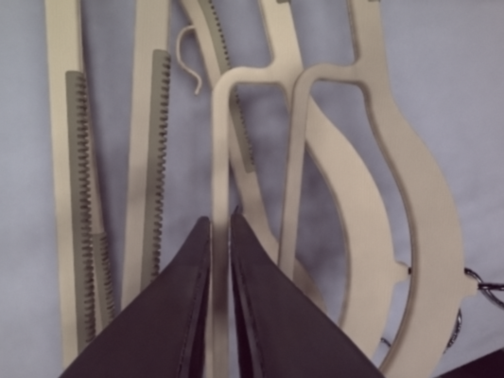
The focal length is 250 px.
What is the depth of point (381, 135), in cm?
9.2
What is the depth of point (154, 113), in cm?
8.4
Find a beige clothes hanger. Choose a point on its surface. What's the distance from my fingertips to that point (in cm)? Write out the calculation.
Where the fingertips would meet: at (220, 225), depth ≈ 10.2 cm
Beige clothes hanger: at (69, 198), depth ≈ 9.1 cm
Ahead = object depth − fingertip depth = 9.1 − 10.2 = -1.1 cm
Right of the fingertips ≈ -5.4 cm
Down from the fingertips ≈ -1.1 cm
Straight-line distance = √(ahead² + right² + down²) = √((-1.1)² + (-5.4)² + (-1.1)²) = 5.6 cm
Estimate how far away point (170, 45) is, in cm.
11.8
